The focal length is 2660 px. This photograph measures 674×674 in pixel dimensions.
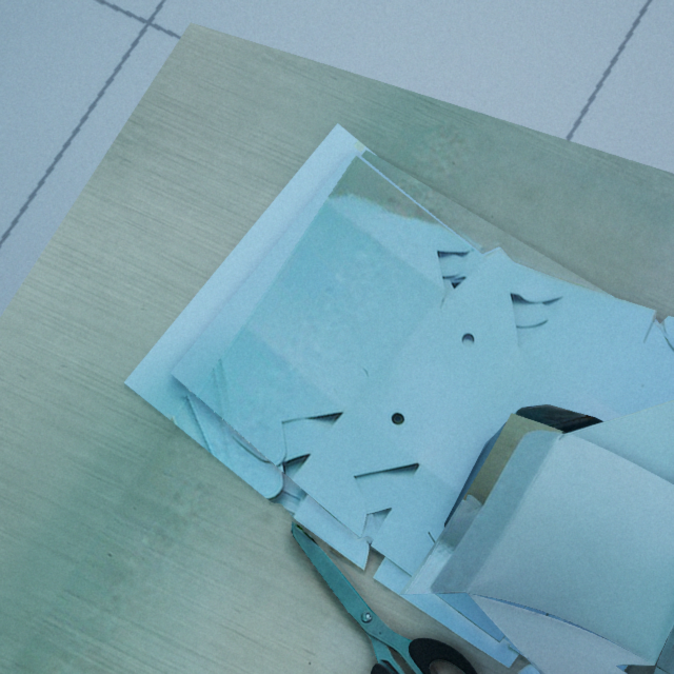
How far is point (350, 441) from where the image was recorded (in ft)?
6.385

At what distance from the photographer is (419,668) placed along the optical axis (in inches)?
73.66

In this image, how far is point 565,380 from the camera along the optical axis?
1961mm

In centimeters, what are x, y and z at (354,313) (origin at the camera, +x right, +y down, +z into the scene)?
(1.3, -1.8, 199.1)

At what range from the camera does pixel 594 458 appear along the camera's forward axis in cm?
183.4

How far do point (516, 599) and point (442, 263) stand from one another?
0.319m

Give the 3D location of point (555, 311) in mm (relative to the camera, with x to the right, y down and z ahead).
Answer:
(163, -19, 1987)

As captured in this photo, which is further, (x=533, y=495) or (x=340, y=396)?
(x=340, y=396)

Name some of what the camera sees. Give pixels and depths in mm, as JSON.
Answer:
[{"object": "black handled scissors", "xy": [418, 648], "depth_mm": 1876}]

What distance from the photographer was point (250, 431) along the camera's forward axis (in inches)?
76.99

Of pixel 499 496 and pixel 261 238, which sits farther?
pixel 261 238

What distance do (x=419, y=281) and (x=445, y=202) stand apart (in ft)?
0.234

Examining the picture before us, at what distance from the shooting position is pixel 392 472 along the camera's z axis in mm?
1935

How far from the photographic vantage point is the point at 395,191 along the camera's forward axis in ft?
6.674

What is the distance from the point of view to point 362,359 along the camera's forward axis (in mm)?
1973

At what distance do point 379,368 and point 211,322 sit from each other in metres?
0.135

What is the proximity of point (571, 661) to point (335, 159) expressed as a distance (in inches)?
19.17
